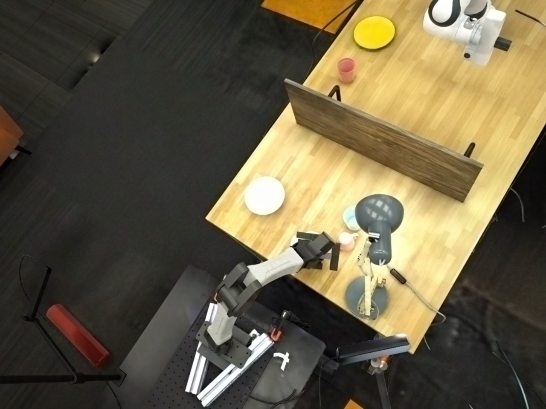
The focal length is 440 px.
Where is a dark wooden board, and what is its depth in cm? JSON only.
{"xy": [416, 151], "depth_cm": 141.4}
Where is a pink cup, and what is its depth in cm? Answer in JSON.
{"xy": [347, 63], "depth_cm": 178.9}
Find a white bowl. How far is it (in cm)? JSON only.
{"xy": [271, 189], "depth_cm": 171.2}
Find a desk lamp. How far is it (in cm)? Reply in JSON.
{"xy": [375, 214], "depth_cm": 115.2}
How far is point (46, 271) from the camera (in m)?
1.390
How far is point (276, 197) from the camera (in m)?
1.696
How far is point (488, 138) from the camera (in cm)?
160.7
